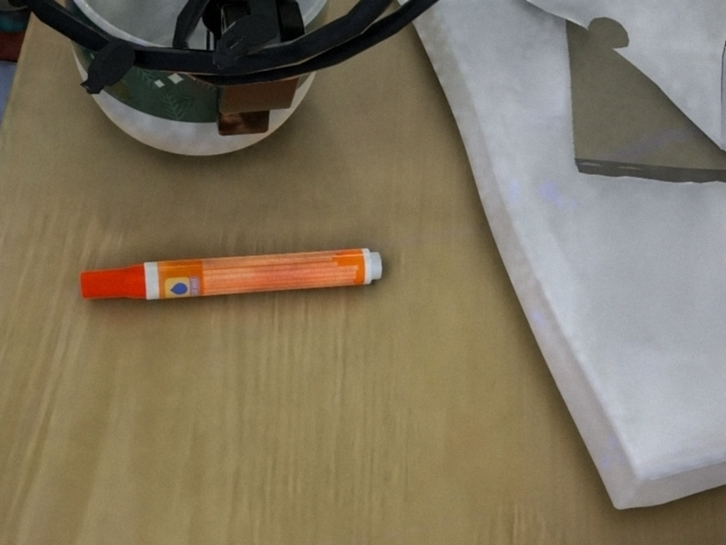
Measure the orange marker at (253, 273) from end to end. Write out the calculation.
Actual size ~ 10.4 cm
Edge pixels: (146, 281), (381, 264)
Size in the image = sqrt((381 - 146)**2 + (281 - 264)**2) = 236 px
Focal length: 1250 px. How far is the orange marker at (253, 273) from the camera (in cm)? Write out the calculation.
Depth = focal length * actual size / size in the image = 1250 * 10.4 / 236 = 55.1 cm
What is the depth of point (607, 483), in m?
0.507
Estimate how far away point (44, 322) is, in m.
0.543
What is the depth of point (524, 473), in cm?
52.7
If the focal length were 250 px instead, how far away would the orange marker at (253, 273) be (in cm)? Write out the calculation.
Depth = focal length * actual size / size in the image = 250 * 10.4 / 236 = 11.0 cm
